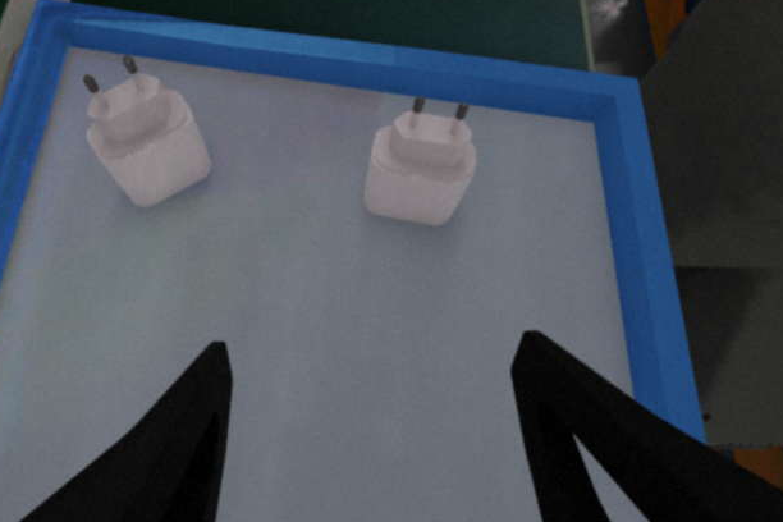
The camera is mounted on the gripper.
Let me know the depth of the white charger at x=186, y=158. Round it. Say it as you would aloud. twenty-five centimetres
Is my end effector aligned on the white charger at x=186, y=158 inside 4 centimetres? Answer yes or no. no
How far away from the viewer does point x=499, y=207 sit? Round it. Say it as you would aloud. twenty-seven centimetres
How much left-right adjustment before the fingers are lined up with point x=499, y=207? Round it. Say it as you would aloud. nine centimetres right
